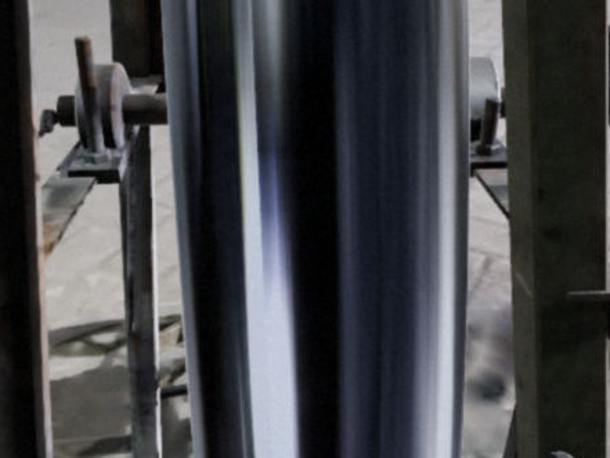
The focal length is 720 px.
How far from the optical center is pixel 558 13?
227mm

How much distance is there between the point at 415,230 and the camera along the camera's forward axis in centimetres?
10.5

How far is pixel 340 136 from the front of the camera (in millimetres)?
103

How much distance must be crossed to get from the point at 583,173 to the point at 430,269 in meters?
0.16

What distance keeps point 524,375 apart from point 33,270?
0.620 ft

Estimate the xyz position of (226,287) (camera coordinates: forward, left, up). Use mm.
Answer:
(105, 12, -8)

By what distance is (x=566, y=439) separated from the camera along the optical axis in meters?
0.27

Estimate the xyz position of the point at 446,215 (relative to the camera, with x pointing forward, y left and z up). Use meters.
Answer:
(0.098, -0.019, 0.002)

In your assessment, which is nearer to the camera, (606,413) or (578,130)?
(578,130)

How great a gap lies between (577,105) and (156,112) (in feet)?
0.75

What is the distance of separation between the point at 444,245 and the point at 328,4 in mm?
37

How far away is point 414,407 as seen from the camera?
0.11 meters

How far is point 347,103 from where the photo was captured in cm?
10.2

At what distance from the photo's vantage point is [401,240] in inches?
4.24

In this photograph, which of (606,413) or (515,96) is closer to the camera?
(515,96)

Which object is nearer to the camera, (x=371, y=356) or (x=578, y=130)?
(x=371, y=356)

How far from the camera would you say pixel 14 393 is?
0.27m
